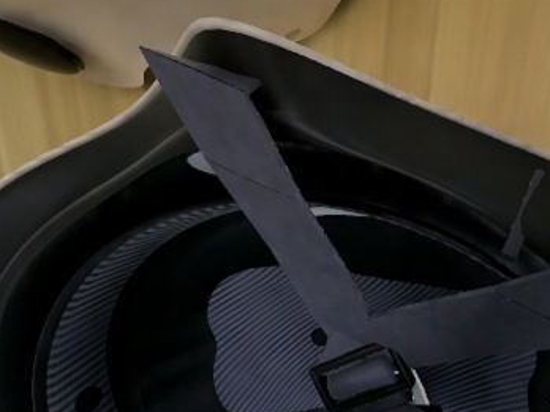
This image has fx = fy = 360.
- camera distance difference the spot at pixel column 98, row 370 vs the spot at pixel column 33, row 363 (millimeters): 22
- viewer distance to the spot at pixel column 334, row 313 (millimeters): 77
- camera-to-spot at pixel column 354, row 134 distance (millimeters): 76
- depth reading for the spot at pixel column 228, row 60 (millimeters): 76
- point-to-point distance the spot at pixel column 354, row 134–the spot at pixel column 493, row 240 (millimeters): 46
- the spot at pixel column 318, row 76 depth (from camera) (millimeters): 76
